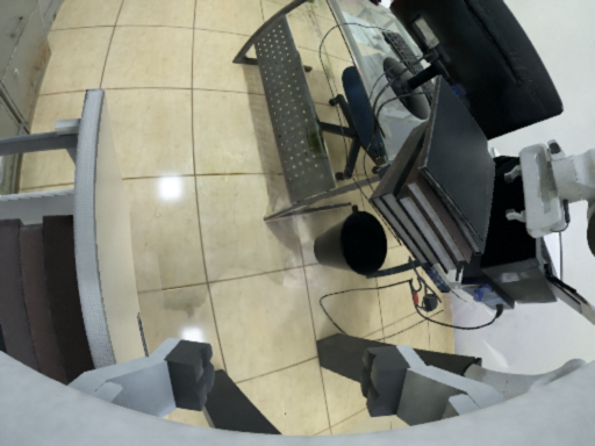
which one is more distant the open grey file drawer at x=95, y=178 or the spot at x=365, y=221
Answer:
spot at x=365, y=221
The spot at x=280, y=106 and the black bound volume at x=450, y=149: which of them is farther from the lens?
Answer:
spot at x=280, y=106
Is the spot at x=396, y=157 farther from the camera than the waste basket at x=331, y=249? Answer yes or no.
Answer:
No.
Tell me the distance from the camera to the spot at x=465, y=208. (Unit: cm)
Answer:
42.3
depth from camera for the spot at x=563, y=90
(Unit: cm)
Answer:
92.4
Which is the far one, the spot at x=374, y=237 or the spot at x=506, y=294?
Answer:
spot at x=374, y=237
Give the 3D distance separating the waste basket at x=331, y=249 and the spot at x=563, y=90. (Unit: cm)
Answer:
163.2
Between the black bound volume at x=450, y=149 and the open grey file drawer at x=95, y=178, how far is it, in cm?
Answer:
50.6
